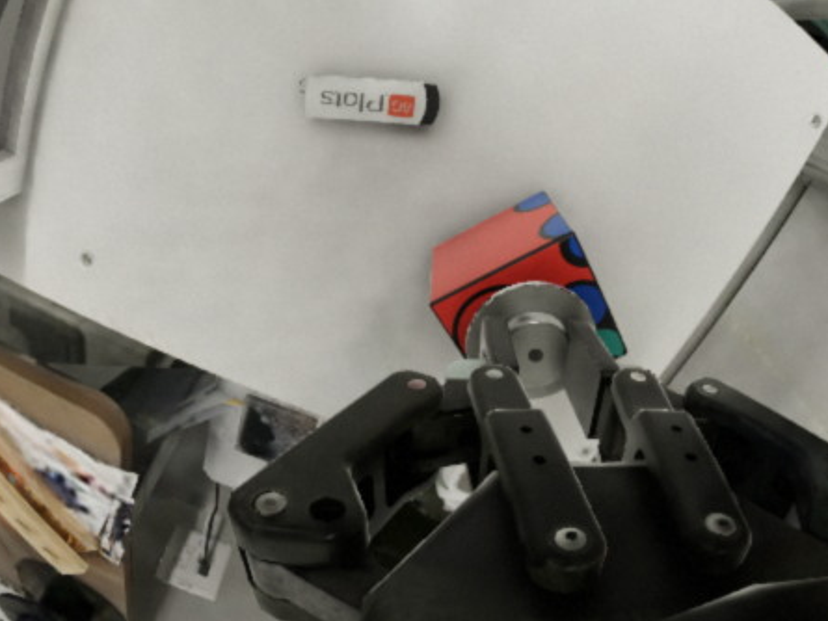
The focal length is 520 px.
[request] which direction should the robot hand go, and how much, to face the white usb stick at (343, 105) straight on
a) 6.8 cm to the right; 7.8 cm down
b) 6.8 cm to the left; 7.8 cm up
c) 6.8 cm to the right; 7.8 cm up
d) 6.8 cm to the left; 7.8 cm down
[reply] b
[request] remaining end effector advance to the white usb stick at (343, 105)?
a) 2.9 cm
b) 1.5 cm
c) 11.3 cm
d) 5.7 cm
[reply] d
